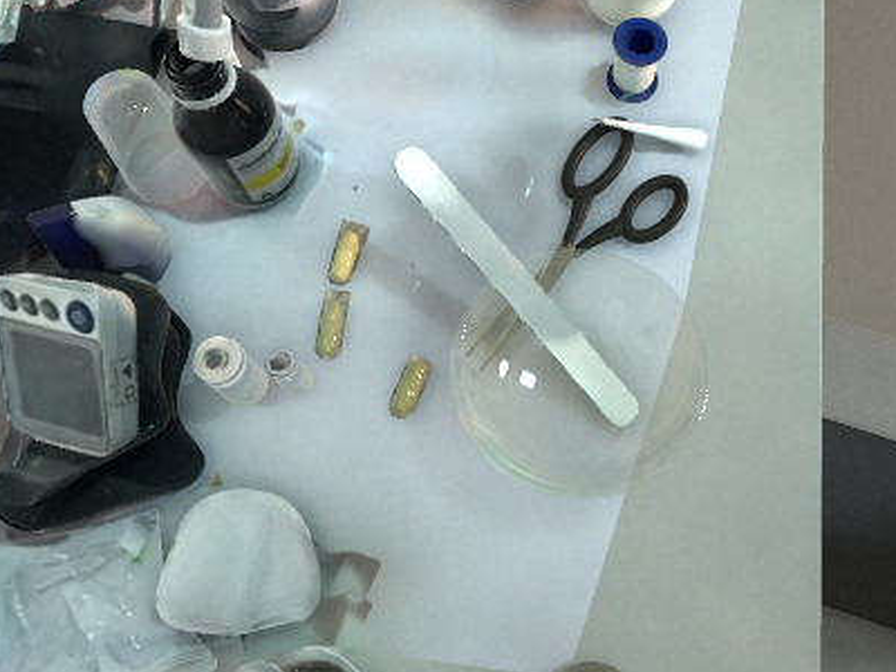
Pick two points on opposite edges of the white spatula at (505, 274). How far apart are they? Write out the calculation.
True span ≈ 16.9 cm
Edges: (399, 150), (629, 418)
Span in the image = sqrt((629 - 399)^2 + (418 - 150)^2) = 353 px
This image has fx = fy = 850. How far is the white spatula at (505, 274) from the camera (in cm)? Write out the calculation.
Distance = focal length * true span / span in the image = 850 * 16.9 / 353 = 40.7 cm
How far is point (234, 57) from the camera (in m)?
0.481
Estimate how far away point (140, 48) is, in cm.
48.8
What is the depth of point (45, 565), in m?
0.399
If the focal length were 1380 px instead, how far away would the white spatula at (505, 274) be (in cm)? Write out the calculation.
Distance = focal length * true span / span in the image = 1380 * 16.9 / 353 = 66.1 cm
